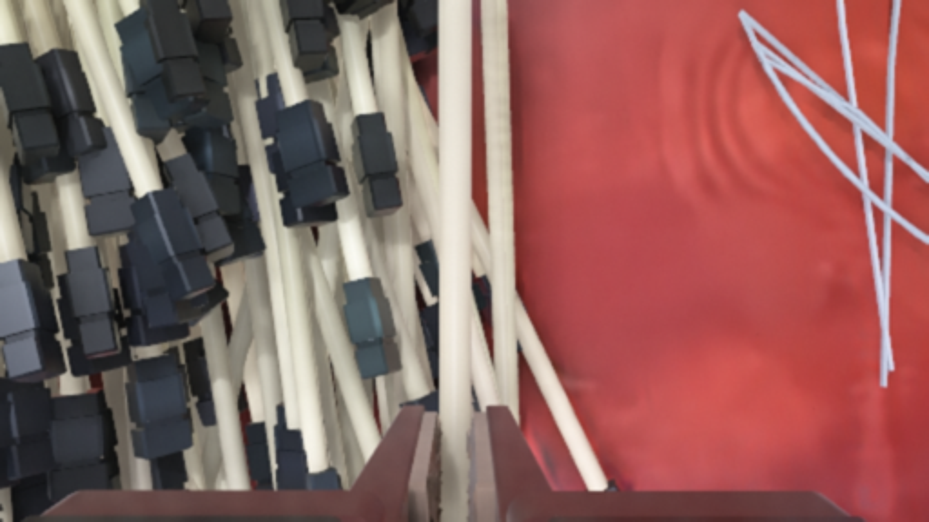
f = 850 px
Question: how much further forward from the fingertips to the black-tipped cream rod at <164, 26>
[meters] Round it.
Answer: 0.03 m ahead.

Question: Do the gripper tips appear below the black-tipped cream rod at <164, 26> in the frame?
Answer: Yes.

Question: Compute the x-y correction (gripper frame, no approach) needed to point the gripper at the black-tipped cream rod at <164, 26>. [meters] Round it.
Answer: Shift it 0.06 m left and 0.08 m up.

